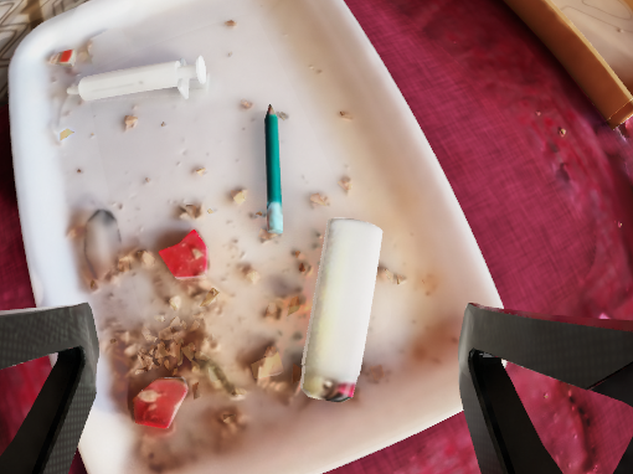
1. Is the surface at [324, 1] on the gripper's right or left side? Tell me briefly.
Right, judging by the image.
2. distance from camera to the red chip seen at [163, 393], in centimeters? Tell me briefly.
About 17.6 cm.
3. Fingertips to the green pencil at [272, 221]: how far, in centimeters? Answer in a sentence.
I estimate 10.1 cm.
